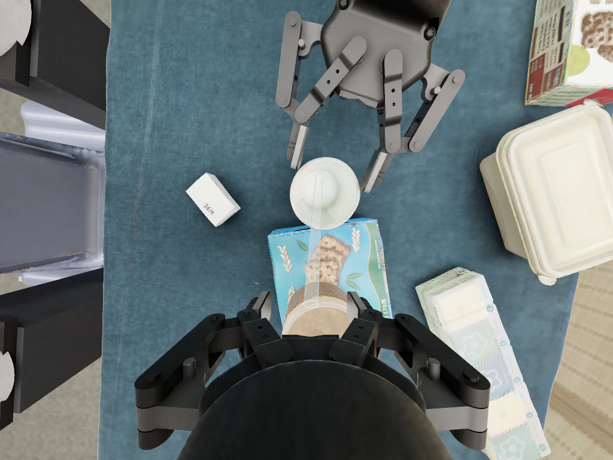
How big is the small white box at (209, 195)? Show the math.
True size ≈ 6.1 cm
Edges: (197, 180), (228, 218)
Size in pixels = √((228 − 197)² + (218 − 180)²) = 49 px
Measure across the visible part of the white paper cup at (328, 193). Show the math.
True size ≈ 7.1 cm
Edges: (289, 193), (360, 193)
Size in pixels = 360 − 289 = 71 px
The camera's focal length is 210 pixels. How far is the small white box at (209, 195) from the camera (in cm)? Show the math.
Distance from the camera = focal length × true size / size in pixels = 210 × 6.1 / 49 = 26.1 cm
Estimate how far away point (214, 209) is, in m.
0.273
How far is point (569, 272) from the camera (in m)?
0.242
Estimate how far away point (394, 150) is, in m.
0.179
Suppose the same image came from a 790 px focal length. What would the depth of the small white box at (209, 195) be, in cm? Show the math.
Distance from the camera = focal length × true size / size in pixels = 790 × 6.1 / 49 = 98.3 cm
